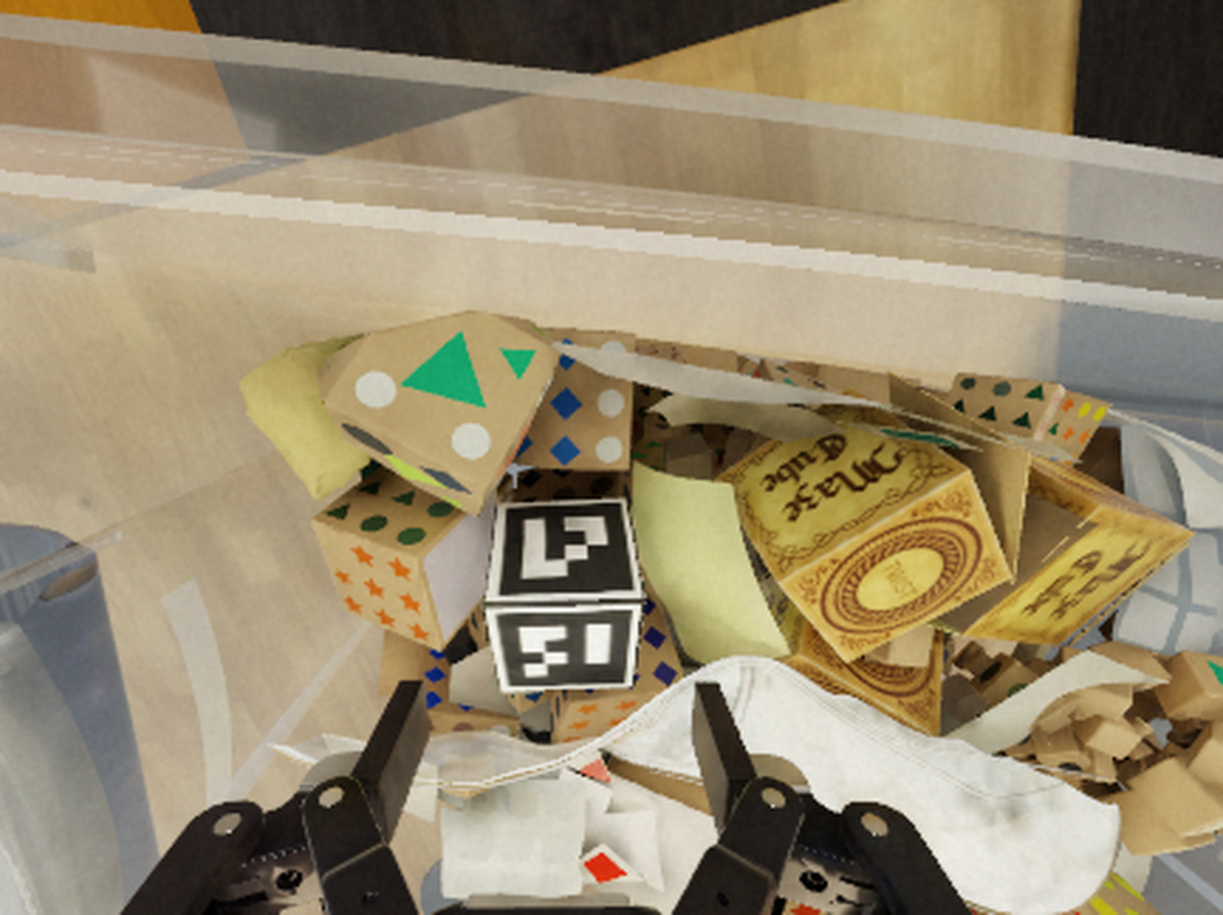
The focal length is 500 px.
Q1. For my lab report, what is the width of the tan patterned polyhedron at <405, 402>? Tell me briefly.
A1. Somewhere near 61 mm.

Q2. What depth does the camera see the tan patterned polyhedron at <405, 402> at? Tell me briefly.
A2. Estimated at 158 mm.

